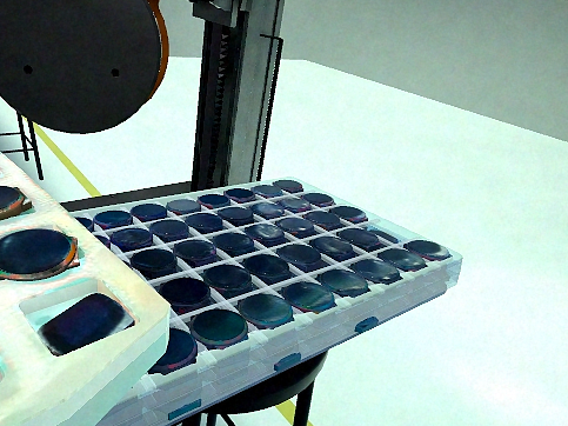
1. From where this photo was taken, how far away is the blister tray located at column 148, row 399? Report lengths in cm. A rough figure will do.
Approx. 33 cm.
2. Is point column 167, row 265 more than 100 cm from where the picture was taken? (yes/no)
No.
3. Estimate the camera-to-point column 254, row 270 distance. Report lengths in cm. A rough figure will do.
Approx. 50 cm.
